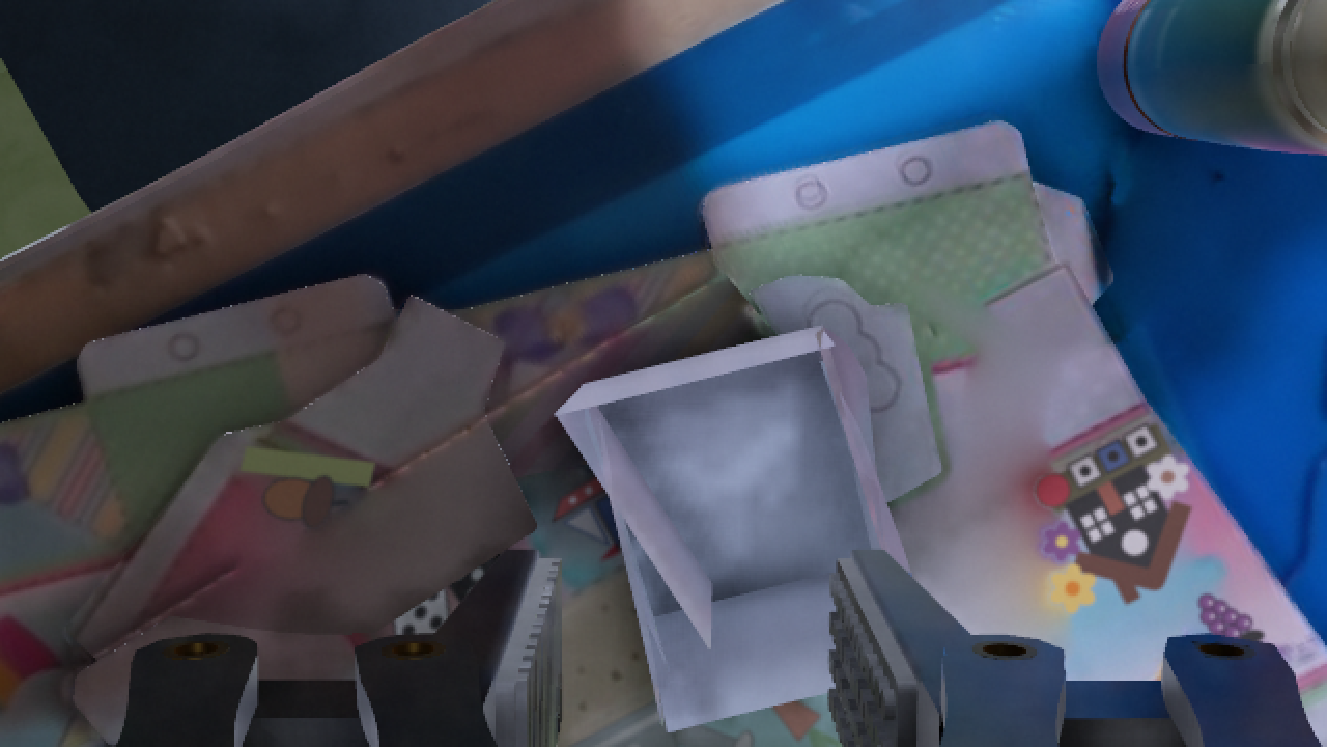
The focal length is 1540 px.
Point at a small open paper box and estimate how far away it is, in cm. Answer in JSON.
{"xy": [786, 426], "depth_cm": 30.1}
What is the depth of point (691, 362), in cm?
28.7
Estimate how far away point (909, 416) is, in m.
0.304
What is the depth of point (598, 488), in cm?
31.0
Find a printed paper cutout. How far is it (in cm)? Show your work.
Pixel: (386, 457)
Endpoints: (242, 429), (387, 624)
Apparent size = sqrt((387 - 242)^2 + (624 - 429)^2) = 243 px
Actual size: about 4.9 cm
Depth = focal length * actual size / apparent size = 1540 * 4.9 / 243 = 31.1 cm
